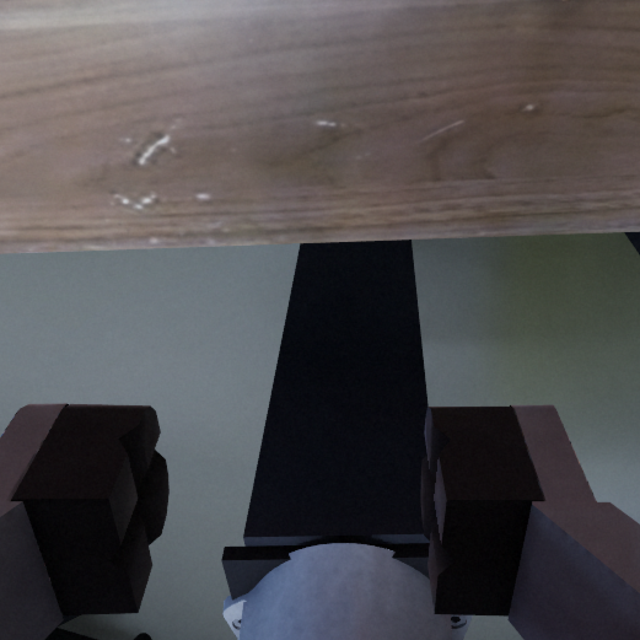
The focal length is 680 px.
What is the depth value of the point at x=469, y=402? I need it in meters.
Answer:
1.514 m
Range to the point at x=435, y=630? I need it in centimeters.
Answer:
45.7 cm
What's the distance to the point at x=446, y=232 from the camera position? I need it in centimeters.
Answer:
34.2 cm
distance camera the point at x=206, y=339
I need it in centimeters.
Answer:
146.5 cm
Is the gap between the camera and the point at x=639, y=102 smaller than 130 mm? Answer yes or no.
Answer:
no
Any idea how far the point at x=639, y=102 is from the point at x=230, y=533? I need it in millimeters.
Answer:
1694 mm
